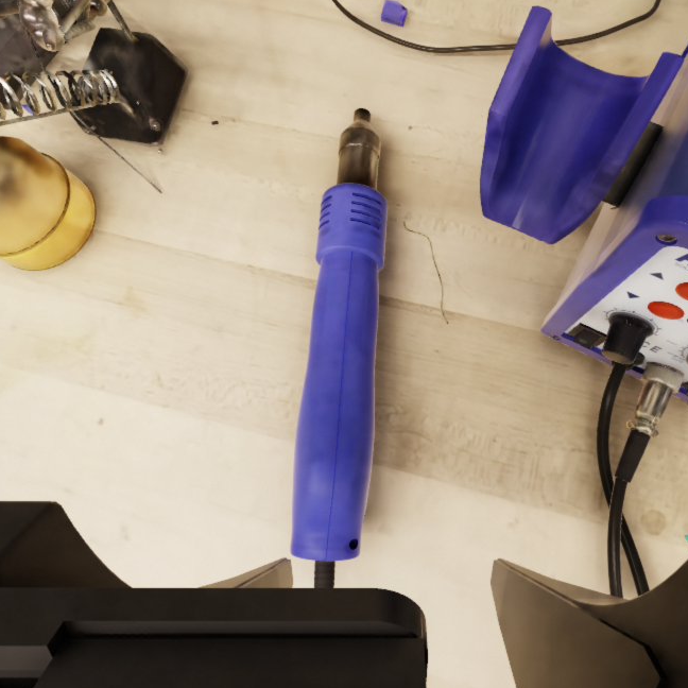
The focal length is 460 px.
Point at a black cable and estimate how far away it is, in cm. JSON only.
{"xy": [607, 409], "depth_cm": 22.4}
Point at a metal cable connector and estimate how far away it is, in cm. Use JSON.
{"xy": [654, 382], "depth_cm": 21.6}
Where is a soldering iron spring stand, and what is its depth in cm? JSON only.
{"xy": [103, 103], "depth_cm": 25.1}
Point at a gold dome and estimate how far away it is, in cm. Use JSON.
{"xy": [79, 199], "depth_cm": 27.3}
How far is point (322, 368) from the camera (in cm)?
21.8
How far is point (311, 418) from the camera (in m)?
0.208
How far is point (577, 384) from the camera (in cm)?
25.2
